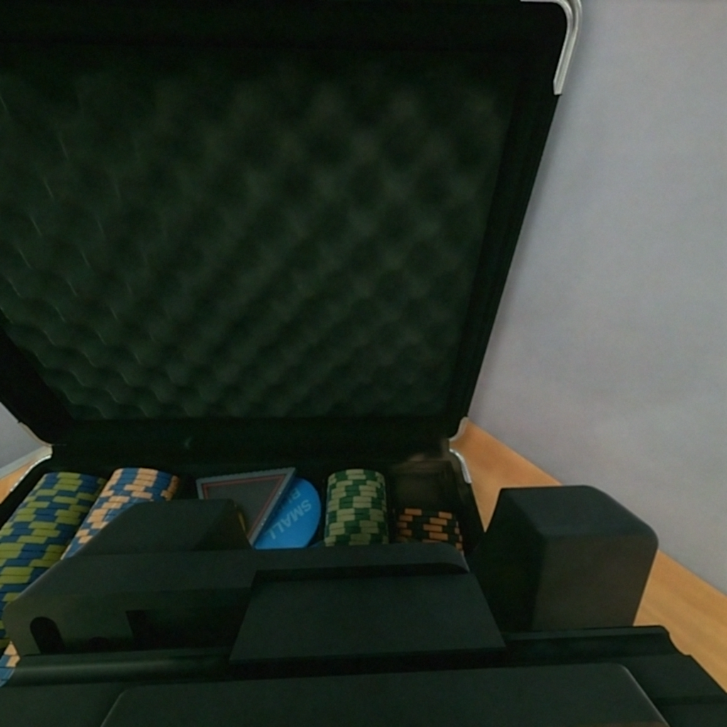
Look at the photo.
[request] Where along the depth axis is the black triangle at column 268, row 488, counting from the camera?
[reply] The depth is 17 cm.
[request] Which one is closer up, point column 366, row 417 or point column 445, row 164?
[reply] Closer: point column 445, row 164
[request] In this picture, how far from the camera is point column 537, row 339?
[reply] Looks like 16 cm.
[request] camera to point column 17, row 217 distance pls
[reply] It's 13 cm away.
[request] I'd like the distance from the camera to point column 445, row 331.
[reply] 16 cm from the camera.
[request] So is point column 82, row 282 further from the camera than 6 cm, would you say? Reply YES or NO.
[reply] YES.
